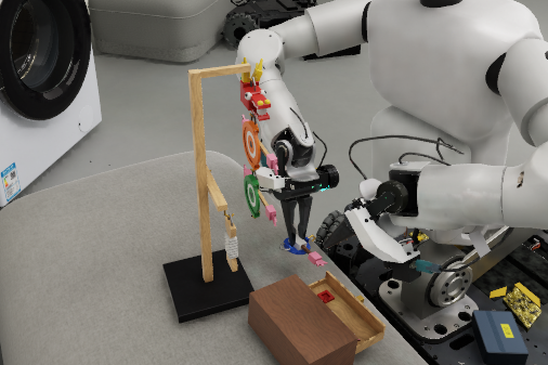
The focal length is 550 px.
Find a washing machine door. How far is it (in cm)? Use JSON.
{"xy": [49, 8], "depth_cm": 167.1}
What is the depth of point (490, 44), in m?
0.746
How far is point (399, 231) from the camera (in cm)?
69.8
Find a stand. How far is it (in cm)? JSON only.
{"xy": [209, 273], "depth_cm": 88.1}
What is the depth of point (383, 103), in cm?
237.1
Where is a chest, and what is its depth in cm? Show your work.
Location: (328, 318)
Opposite edges: (271, 353), (350, 291)
Apparent size = √((350 - 271)² + (353 - 291)²) = 100 px
Physical size ≈ 15.4 cm
Depth = focal length · physical size / apparent size = 550 · 15.4 / 100 = 84.7 cm
